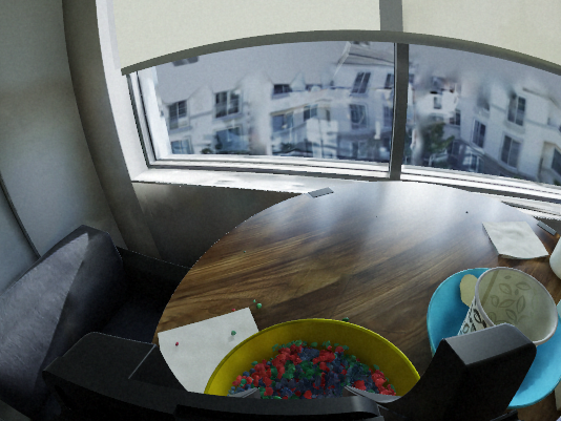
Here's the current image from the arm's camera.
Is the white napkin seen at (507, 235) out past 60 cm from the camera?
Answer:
No.
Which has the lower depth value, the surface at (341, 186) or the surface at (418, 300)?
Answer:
The surface at (418, 300).
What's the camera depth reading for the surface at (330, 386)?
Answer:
20.9 cm.
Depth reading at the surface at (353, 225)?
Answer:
47.0 cm.
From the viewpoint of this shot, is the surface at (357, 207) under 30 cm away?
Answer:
No.
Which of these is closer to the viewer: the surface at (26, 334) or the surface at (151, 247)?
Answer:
The surface at (26, 334).
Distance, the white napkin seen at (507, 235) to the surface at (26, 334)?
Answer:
148.9 cm.
